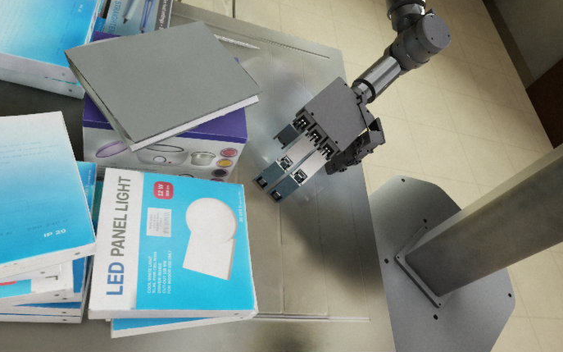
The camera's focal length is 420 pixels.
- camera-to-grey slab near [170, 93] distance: 21.6in
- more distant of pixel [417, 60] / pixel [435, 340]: pixel [435, 340]
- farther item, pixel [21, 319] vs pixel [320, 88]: pixel [320, 88]
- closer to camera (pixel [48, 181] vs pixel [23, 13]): pixel [48, 181]
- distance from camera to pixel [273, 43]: 38.3in
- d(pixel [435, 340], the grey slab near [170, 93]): 34.9in
